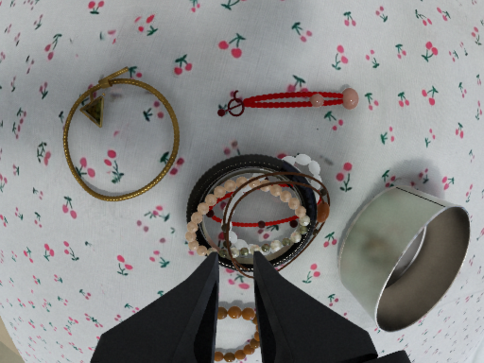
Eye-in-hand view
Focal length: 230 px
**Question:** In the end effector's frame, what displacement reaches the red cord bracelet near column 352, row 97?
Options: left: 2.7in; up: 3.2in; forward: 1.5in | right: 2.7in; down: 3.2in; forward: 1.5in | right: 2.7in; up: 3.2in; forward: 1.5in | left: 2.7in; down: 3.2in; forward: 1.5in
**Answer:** right: 2.7in; up: 3.2in; forward: 1.5in

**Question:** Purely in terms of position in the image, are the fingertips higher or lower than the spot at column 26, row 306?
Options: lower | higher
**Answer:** higher

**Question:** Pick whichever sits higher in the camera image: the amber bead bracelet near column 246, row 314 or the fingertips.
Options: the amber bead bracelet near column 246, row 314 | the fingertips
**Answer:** the fingertips

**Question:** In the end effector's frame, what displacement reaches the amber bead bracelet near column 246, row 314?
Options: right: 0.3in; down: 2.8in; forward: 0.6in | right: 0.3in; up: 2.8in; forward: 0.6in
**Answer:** right: 0.3in; down: 2.8in; forward: 0.6in

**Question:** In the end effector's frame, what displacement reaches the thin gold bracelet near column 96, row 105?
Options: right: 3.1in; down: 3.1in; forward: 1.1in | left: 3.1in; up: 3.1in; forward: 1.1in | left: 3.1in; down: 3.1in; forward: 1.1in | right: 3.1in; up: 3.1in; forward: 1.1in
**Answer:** left: 3.1in; up: 3.1in; forward: 1.1in

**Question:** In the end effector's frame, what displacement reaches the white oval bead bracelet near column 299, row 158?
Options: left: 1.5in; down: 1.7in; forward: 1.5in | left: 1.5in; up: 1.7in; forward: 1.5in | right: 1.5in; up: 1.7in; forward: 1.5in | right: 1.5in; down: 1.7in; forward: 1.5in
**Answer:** right: 1.5in; up: 1.7in; forward: 1.5in

